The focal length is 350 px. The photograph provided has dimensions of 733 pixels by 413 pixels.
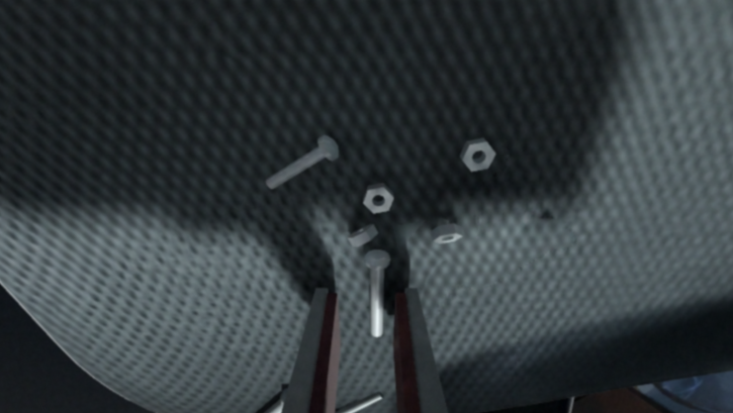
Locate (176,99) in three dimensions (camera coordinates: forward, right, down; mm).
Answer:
(86, -46, -26)

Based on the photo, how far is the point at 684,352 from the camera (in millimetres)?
133

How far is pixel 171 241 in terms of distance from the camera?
0.106 m

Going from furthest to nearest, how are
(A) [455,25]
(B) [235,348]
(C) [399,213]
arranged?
1. (B) [235,348]
2. (C) [399,213]
3. (A) [455,25]

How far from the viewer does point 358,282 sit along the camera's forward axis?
0.113 meters

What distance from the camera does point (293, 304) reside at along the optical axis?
0.117 metres

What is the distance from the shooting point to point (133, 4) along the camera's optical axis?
0.077 m

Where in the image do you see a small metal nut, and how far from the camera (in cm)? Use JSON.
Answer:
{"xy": [477, 163], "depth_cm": 9.1}

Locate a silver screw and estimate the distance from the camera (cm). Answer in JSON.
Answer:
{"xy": [377, 276], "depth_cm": 10.6}

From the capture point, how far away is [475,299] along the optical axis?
0.385ft

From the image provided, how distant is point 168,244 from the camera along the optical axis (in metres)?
0.106

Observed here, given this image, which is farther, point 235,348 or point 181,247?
point 235,348

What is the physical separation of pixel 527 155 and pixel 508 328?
0.214 feet

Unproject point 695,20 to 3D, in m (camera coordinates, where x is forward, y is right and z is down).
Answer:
(0.078, 0.074, -0.042)

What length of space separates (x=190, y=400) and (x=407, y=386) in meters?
0.111

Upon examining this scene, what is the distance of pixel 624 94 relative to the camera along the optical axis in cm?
8.6

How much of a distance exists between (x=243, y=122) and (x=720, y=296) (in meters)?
0.164

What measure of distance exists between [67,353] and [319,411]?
0.117m
